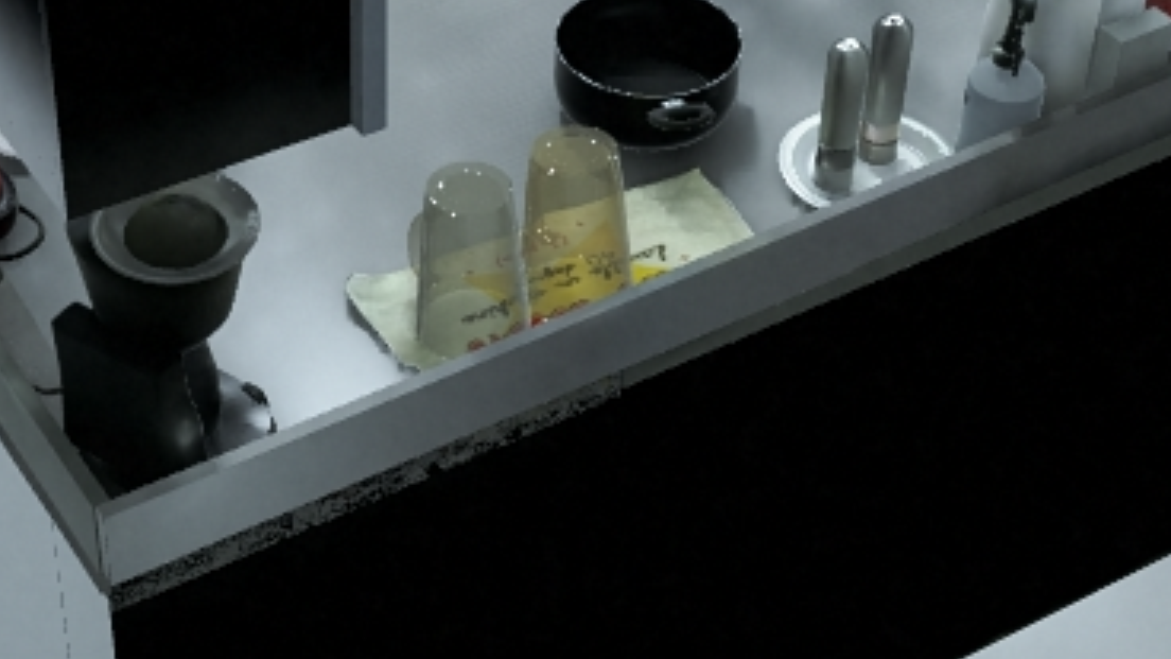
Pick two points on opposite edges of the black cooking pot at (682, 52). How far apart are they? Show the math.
Actual span ~ 25.5 cm
Edge pixels: (562, 16), (728, 112)
Span in pixels = sqrt((728 - 562)**2 + (112 - 16)**2) = 192 px
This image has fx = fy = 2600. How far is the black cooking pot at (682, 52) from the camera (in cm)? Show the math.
Depth = focal length * actual span / span in pixels = 2600 * 25.5 / 192 = 345.3 cm
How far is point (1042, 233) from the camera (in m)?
3.340
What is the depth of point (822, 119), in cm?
320.7
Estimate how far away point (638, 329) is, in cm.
300.1
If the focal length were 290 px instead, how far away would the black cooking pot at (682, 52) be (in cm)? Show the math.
Depth = focal length * actual span / span in pixels = 290 * 25.5 / 192 = 38.5 cm
